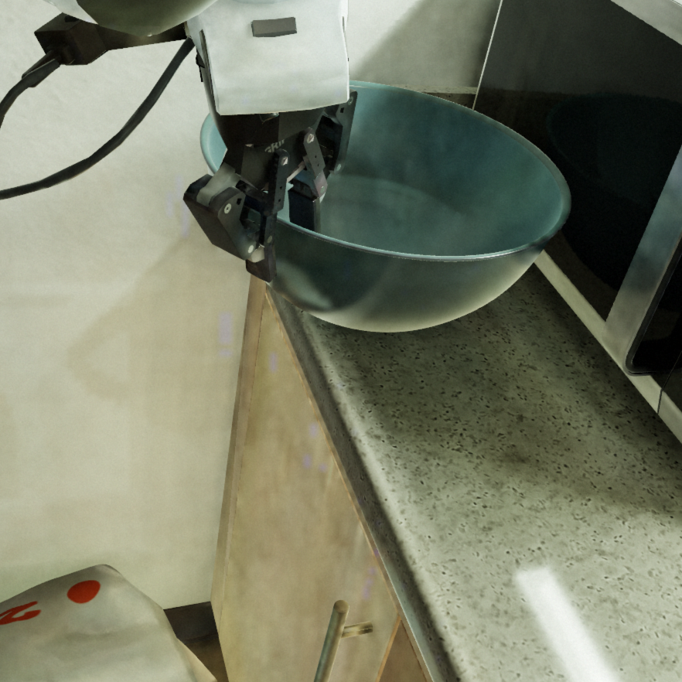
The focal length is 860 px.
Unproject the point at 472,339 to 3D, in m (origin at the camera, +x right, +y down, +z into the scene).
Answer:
(0.111, -0.002, 0.720)

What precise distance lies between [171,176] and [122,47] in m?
0.409

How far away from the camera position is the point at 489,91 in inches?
32.70

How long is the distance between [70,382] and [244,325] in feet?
0.690

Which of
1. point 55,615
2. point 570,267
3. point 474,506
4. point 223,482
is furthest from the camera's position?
point 223,482

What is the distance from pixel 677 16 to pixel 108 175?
53.0cm

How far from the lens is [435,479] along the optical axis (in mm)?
586

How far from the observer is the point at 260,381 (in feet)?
3.150

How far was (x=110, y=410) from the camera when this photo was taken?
1038 millimetres

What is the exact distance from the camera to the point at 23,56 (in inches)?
29.28

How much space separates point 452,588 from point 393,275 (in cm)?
20.5

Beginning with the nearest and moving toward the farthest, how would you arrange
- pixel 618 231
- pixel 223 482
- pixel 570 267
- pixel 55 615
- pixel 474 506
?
pixel 474 506
pixel 618 231
pixel 570 267
pixel 55 615
pixel 223 482

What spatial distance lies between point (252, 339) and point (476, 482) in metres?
0.452

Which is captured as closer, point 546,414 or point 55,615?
point 546,414

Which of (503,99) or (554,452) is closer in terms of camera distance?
(554,452)

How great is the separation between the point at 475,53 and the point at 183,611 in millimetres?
944

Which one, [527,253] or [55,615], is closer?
[527,253]

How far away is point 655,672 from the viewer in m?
0.495

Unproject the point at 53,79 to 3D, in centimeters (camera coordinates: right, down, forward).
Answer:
(-25.8, -23.5, 76.4)

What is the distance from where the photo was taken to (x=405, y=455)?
1.966ft

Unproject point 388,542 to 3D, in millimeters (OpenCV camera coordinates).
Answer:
(30, 128, 549)

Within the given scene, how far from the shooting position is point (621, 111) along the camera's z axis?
645mm

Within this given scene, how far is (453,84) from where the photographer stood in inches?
35.21
